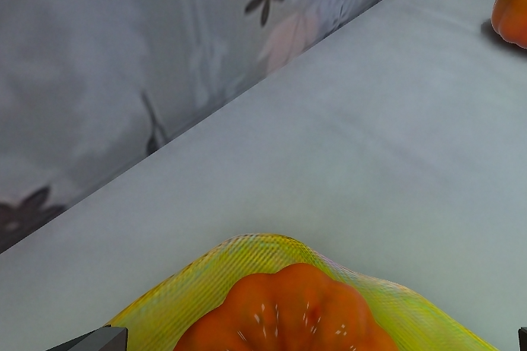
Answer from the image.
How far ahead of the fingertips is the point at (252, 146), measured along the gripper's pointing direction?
Ignoring sideways offset, the point at (252, 146) is ahead of the fingertips along the gripper's axis by 0.116 meters.
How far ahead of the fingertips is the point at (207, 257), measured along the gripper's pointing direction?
Ignoring sideways offset, the point at (207, 257) is ahead of the fingertips along the gripper's axis by 0.017 meters.
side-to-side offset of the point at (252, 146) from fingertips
The left/right gap between the gripper fingers and the point at (252, 146) measures 0.032 meters left.
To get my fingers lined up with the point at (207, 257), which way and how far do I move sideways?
Lining my fingers up with the point at (207, 257) takes a sideways move of 0.037 meters left.
